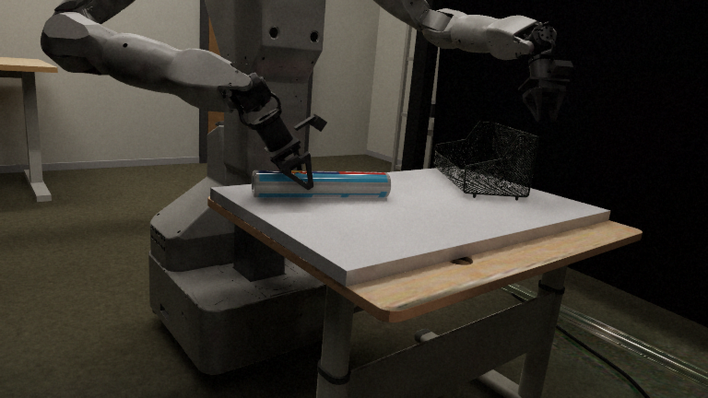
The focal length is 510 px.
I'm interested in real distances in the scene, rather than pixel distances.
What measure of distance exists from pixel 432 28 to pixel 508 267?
98.1 cm

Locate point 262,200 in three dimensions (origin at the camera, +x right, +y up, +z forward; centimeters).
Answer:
(-19.0, -0.3, 106.4)

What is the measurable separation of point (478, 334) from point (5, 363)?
1.31 meters

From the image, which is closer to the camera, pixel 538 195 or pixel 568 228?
pixel 568 228

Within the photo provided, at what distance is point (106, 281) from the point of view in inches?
77.94

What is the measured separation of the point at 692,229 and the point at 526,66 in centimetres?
91.8

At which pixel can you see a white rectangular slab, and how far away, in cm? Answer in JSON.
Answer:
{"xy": [440, 228], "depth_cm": 98.8}

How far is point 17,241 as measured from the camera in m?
2.27

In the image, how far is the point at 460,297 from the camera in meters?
0.78

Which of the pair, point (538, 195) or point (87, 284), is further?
point (87, 284)

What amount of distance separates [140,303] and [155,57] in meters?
1.11

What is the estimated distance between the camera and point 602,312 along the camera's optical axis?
82.30 inches

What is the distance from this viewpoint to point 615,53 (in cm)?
190.8

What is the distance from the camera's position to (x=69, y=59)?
107.4cm

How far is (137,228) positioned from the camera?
101.02 inches

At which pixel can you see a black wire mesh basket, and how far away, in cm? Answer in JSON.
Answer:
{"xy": [516, 193], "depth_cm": 124.5}

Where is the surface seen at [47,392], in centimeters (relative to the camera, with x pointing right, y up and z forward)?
(-80.2, -50.8, 134.3)

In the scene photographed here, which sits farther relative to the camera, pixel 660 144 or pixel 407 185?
pixel 660 144

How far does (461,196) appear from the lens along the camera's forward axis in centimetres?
124.0
